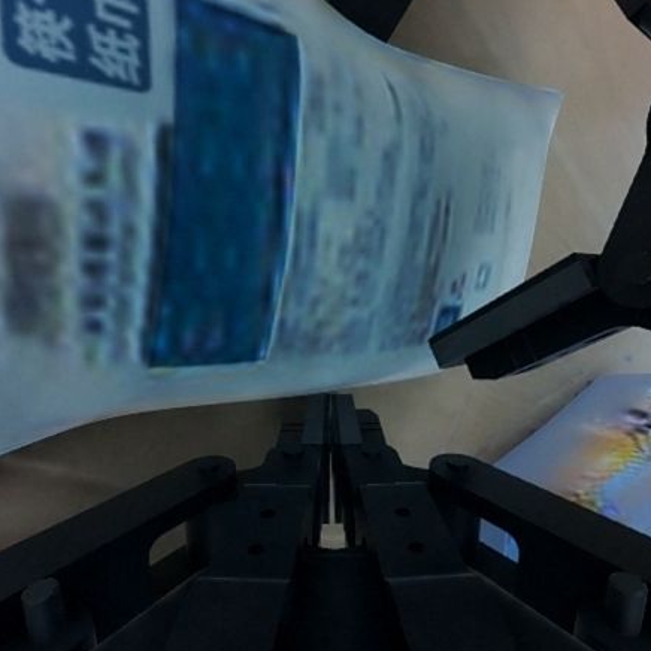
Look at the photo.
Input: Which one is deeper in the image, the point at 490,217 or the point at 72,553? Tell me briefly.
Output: The point at 490,217 is farther.
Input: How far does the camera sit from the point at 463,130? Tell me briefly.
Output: Depth: 12.9 cm.
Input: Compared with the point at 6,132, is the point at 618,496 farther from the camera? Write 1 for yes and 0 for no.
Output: 1
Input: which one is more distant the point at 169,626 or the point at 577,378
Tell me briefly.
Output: I'd go with the point at 577,378.
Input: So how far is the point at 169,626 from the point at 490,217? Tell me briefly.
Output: About 12.6 cm.
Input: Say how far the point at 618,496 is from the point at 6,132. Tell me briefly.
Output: approx 23.6 cm
